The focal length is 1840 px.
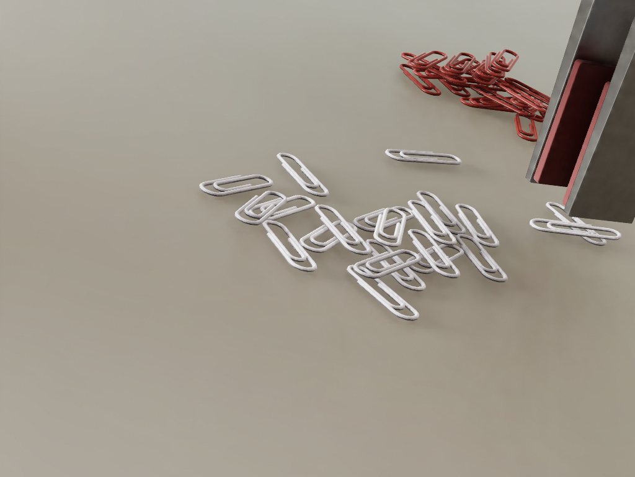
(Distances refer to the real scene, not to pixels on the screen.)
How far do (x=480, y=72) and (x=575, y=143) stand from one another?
0.122m

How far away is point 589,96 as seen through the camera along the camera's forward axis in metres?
0.573

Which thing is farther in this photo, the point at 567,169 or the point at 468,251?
the point at 567,169

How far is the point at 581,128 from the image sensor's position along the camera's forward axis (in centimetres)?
57.8

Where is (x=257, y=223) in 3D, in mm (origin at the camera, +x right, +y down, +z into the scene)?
(-17, -4, 509)

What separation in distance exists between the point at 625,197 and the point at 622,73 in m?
0.043

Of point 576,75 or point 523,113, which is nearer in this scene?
point 576,75

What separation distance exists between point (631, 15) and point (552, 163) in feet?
0.170

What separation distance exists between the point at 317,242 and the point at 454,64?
0.659ft

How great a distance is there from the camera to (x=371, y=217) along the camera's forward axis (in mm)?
544

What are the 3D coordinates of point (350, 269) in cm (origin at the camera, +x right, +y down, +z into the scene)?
(0.9, 0.8, 50.2)

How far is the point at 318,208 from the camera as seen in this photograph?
531mm

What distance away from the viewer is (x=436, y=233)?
0.542m

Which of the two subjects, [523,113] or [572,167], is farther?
[523,113]

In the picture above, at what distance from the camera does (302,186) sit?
1.809 ft

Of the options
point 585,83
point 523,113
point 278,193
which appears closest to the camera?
point 278,193

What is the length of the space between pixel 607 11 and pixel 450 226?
8.2cm

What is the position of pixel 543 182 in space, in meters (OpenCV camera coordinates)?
(0.072, -0.018, 0.582)

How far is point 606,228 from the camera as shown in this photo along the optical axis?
586 millimetres

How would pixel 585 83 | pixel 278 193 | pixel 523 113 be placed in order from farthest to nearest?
pixel 523 113, pixel 585 83, pixel 278 193

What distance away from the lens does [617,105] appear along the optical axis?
0.549m

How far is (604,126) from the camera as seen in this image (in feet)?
1.809
